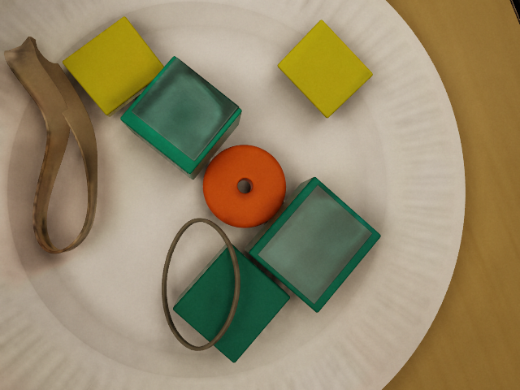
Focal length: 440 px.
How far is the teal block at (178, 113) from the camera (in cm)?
17.6
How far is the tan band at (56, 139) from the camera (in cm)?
18.3
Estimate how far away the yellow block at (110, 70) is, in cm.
18.3
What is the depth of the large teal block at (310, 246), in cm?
17.3
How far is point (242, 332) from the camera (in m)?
0.167
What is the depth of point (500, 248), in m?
0.211
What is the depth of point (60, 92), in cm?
18.1
